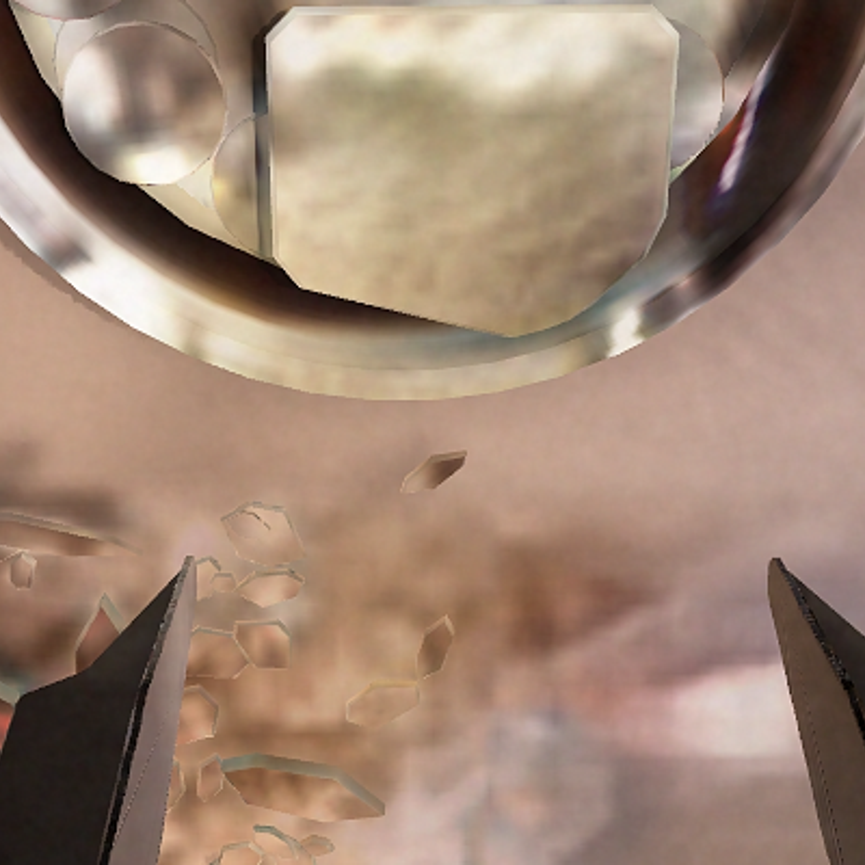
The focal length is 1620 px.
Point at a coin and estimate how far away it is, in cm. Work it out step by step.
Pixel: (158, 104)
Edges: (86, 43), (205, 162)
Apparent size = √((205 − 86)² + (162 − 43)²) = 168 px
Physical size ≈ 2.4 cm
Distance = focal length × physical size ÷ apparent size = 1620 × 2.4 ÷ 168 = 23.1 cm
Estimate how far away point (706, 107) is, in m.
0.246
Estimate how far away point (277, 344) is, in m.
0.250
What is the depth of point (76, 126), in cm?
24.4
